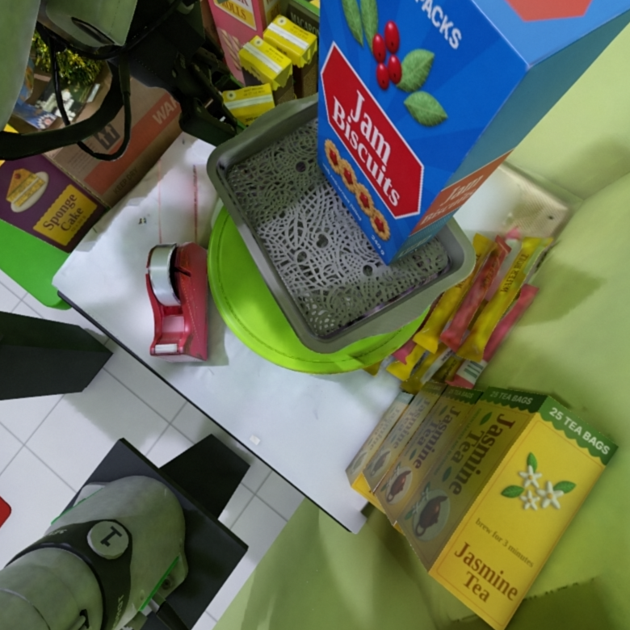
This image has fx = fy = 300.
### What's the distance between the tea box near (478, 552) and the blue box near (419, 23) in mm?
Somewhere around 284mm.

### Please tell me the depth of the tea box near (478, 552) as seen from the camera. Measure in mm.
Looks like 188mm.

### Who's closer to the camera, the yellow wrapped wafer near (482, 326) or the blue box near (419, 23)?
The blue box, it seems.

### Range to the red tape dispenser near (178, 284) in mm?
Around 381mm.

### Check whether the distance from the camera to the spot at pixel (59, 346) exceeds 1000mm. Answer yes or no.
No

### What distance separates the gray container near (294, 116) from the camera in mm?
About 320mm from the camera.

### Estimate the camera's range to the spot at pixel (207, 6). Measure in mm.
440mm.

